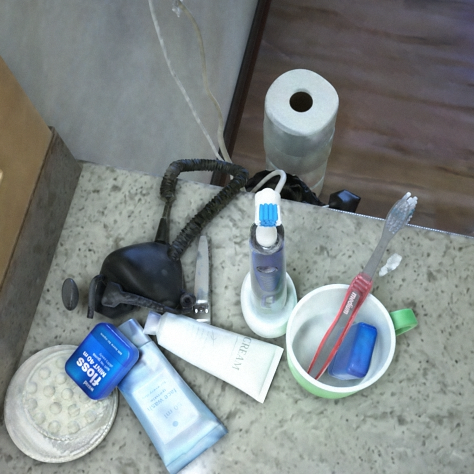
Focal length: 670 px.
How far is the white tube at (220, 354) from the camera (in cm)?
54.1
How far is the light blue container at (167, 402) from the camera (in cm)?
51.4
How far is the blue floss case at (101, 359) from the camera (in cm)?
50.5
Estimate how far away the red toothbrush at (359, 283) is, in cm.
44.7
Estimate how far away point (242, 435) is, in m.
0.536
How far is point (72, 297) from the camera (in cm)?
53.7
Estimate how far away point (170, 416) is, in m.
0.527
